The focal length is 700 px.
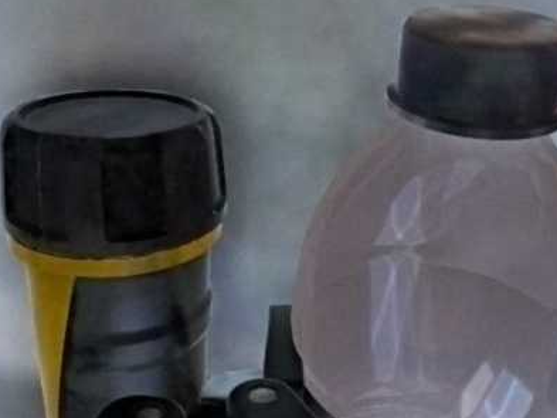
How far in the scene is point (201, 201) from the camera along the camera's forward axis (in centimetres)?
15.2

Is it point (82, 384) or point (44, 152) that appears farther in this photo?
point (82, 384)

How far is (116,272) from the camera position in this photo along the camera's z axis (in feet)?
0.48

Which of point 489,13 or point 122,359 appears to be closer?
point 489,13

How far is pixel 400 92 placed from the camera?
0.12 metres

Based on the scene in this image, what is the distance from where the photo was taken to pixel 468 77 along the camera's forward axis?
106 mm

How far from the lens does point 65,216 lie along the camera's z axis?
0.14 meters

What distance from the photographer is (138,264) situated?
0.483 ft

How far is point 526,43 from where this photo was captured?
0.345 ft

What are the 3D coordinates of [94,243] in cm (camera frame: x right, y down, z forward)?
(-3.8, 0.7, 14.2)

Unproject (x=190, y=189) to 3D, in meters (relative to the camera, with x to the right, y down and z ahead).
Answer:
(-0.019, -0.004, 0.148)

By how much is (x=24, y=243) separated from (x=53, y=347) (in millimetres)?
29

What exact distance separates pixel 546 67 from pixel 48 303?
4.48 inches

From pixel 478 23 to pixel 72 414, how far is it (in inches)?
4.93

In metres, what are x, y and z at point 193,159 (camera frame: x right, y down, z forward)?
(-0.018, -0.010, 0.148)

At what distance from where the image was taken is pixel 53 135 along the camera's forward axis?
0.458ft

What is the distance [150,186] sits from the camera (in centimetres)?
14.4

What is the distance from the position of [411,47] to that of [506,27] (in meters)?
0.02

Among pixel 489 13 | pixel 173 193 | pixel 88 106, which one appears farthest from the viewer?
pixel 88 106

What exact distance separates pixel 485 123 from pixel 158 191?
6.8 centimetres

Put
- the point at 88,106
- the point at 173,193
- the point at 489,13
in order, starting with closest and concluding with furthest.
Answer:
1. the point at 489,13
2. the point at 173,193
3. the point at 88,106

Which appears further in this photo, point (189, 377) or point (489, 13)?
point (189, 377)

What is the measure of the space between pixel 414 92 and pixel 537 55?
19 millimetres
